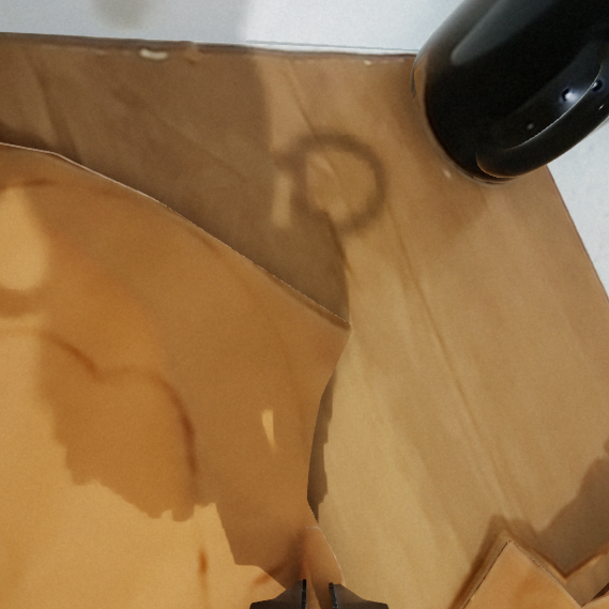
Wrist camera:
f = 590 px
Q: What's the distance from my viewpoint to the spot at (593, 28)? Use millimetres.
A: 213 millimetres
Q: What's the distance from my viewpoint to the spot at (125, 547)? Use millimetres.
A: 161 millimetres
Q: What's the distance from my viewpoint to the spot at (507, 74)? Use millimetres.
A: 240 millimetres
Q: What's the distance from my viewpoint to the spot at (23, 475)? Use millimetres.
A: 155 millimetres
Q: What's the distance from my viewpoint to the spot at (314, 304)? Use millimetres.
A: 217 millimetres
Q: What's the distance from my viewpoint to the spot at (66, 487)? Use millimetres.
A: 159 millimetres
